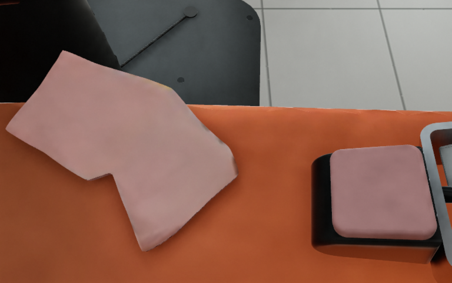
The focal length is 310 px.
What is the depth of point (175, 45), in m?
0.599
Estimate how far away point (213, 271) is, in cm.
10.7
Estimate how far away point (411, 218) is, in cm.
6.4
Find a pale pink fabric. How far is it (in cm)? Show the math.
Location: (67, 110)
Edge pixels: (89, 180), (171, 88)
Span in pixels = √((171 - 89)² + (180 - 88)²) = 123 px
Physical span ≈ 4.8 cm
Depth = focal length · physical span / span in pixels = 310 · 4.8 / 123 = 12.1 cm
